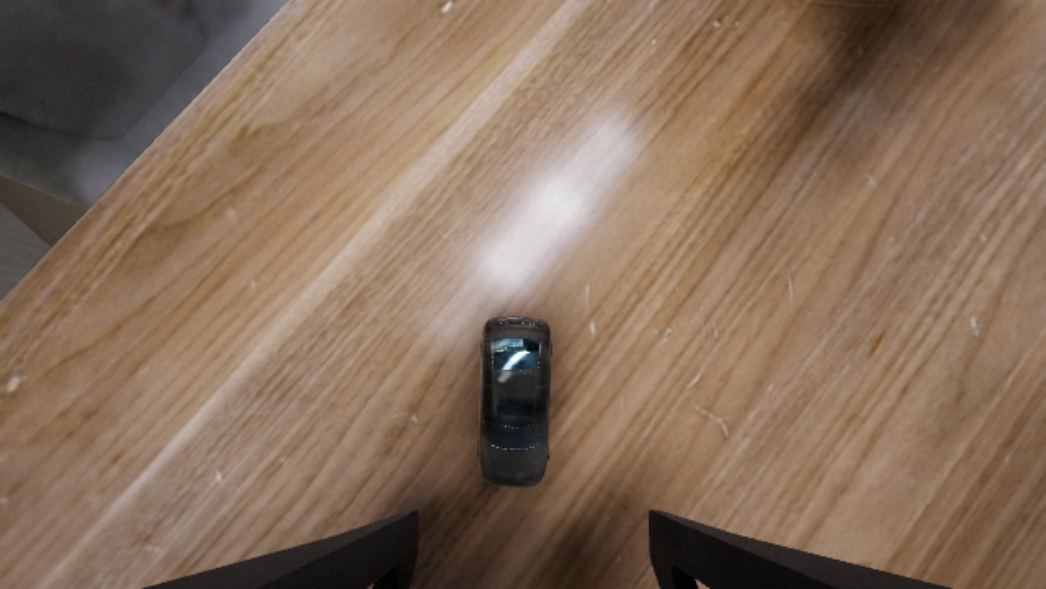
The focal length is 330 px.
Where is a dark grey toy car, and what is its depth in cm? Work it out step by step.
Pixel: (515, 465)
Endpoints: (511, 487), (517, 315)
Apparent span = √((517 − 511)² + (487 − 315)²) = 172 px
Physical span ≈ 7.2 cm
Distance = focal length × physical span ÷ apparent span = 330 × 7.2 ÷ 172 = 13.8 cm
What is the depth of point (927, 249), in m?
0.158
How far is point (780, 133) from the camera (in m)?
0.162
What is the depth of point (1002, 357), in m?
0.154
